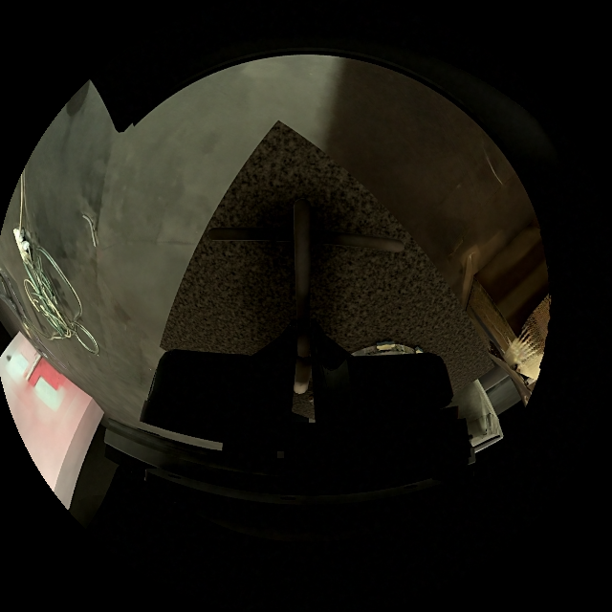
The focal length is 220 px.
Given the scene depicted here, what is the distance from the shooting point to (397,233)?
0.454 feet

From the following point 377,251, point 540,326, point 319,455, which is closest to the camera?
point 319,455

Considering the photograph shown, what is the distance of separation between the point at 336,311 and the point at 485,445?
0.45 meters

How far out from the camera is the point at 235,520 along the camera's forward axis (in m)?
0.02

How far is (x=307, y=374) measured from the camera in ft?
0.55

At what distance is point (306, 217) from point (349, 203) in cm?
4.8

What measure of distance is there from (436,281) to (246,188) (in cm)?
16.4

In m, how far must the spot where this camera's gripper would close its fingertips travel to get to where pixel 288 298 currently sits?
0.04

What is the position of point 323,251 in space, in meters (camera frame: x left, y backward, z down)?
(-0.013, -0.150, -0.039)

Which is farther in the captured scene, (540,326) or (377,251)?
(540,326)

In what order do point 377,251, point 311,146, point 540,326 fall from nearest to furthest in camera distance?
point 311,146, point 377,251, point 540,326

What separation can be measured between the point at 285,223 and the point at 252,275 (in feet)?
0.16

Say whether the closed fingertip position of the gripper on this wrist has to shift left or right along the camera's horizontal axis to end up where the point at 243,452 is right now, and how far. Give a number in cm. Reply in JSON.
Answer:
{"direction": "left", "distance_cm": 2.2}

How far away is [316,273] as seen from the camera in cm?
16.2

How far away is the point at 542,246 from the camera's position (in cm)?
22.6

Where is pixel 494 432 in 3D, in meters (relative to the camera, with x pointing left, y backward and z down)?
(-0.362, -0.249, 0.243)

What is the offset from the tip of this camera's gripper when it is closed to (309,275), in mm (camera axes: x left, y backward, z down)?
(-4, 24, -24)

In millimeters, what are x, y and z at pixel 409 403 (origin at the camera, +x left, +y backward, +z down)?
(-17, -30, 16)

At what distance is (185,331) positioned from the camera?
0.21 m

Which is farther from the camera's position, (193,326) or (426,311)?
(193,326)

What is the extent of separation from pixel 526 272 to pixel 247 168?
1.530 feet

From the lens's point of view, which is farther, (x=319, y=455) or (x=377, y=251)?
(x=377, y=251)

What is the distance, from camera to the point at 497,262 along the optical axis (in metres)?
0.32

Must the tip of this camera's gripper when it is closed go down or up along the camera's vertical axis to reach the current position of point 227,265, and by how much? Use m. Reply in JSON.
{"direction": "up", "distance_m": 0.039}

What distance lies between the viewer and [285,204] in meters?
0.13

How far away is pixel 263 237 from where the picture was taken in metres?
0.11
